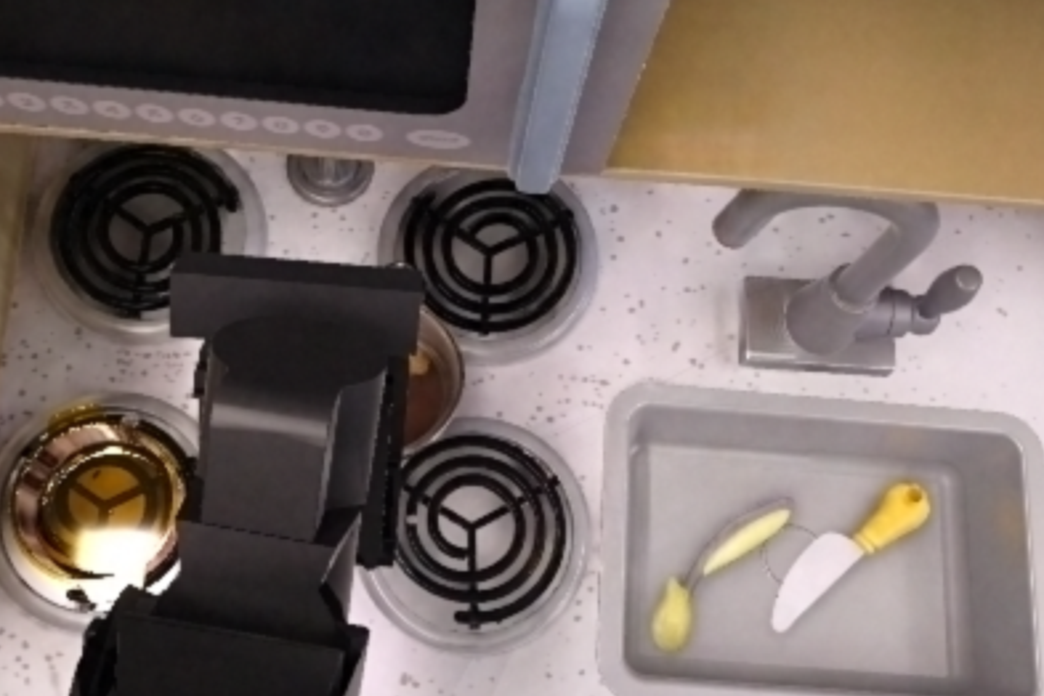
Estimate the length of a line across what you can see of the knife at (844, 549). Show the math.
True size: about 12.2 cm
Edge pixels: (773, 606), (921, 489)
Apparent size = sqrt((921 - 773)^2 + (606 - 489)^2) = 189 px
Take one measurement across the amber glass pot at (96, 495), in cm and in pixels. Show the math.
True size: about 8.6 cm
Edge pixels: (53, 578), (142, 430)
Apparent size = sqrt((142 - 53)^2 + (578 - 430)^2) = 173 px
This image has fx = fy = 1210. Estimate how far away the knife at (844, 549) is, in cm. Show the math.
Depth = focal length * true size / apparent size = 1210 * 12.2 / 189 = 78.1 cm
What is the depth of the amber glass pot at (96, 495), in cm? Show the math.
Depth = focal length * true size / apparent size = 1210 * 8.6 / 173 = 60.2 cm
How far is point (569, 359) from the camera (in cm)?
72.0
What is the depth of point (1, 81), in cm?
44.8
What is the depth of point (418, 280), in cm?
45.0
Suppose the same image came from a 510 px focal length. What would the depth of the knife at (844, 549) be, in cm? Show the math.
Depth = focal length * true size / apparent size = 510 * 12.2 / 189 = 32.9 cm
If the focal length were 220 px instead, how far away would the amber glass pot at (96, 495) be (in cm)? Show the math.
Depth = focal length * true size / apparent size = 220 * 8.6 / 173 = 10.9 cm
